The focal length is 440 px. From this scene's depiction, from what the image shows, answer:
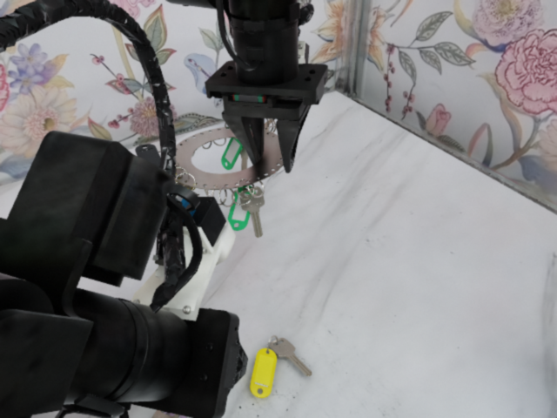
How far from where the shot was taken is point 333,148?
2.587 feet

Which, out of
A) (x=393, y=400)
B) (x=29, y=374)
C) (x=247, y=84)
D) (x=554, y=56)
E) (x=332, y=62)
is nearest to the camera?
(x=29, y=374)

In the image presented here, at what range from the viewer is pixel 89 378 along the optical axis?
20.8 centimetres

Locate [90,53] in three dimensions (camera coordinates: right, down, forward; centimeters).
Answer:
(-31.0, -25.7, 72.4)

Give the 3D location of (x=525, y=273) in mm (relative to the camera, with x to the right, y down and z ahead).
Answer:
(306, 79, 544)

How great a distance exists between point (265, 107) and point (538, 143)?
538 mm

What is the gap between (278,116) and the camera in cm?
38.7

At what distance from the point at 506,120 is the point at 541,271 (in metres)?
0.31

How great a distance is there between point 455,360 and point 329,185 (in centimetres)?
32.9

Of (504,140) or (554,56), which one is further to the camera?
(504,140)

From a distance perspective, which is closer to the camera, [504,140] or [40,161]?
[40,161]

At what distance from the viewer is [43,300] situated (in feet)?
0.53

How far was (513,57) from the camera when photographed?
69.6cm

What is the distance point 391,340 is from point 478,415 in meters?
0.10

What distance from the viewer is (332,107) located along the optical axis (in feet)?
3.02

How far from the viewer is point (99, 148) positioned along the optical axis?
0.662ft

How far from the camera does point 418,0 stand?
2.685ft
